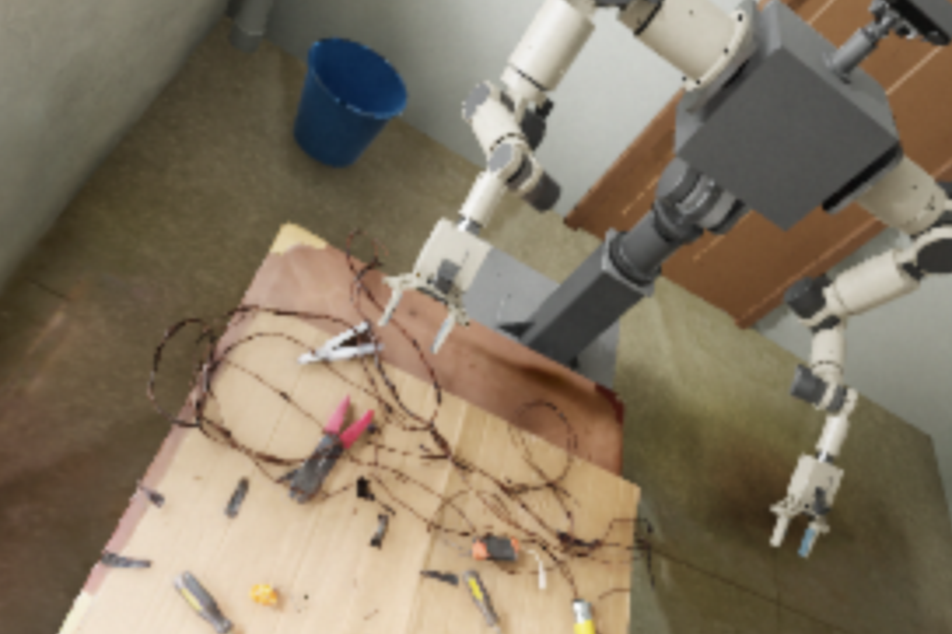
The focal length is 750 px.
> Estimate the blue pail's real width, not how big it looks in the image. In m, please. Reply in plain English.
About 0.27 m, judging by the image.
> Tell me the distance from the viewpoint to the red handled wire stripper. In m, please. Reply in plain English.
Around 1.07 m.
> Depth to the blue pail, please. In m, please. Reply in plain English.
Estimated at 2.30 m.
